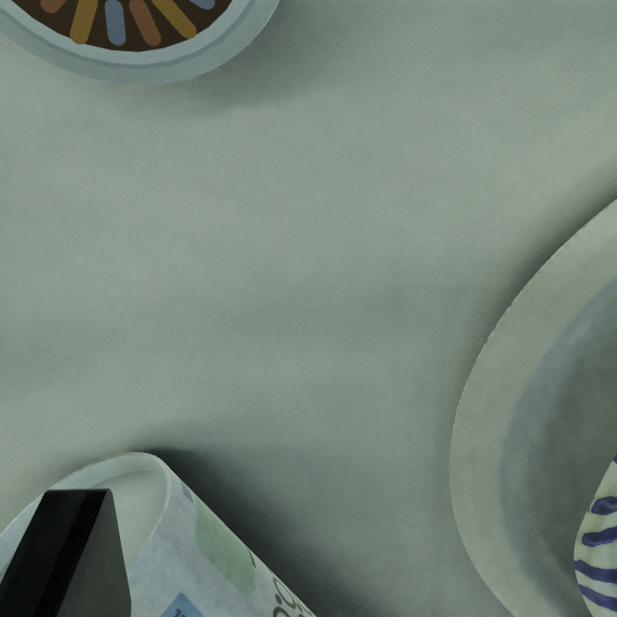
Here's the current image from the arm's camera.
[request] I need the offset from my fingertips to the surface at (214, 185) along my own left/right, up/down and forward/back axes.
[reply] Left 3.8 centimeters; up 0.3 centimeters; forward 10.1 centimeters.
[request] Determine which is closer to the fingertips between the surface at (157, 275) and the surface at (220, 438).
[reply] The surface at (157, 275).
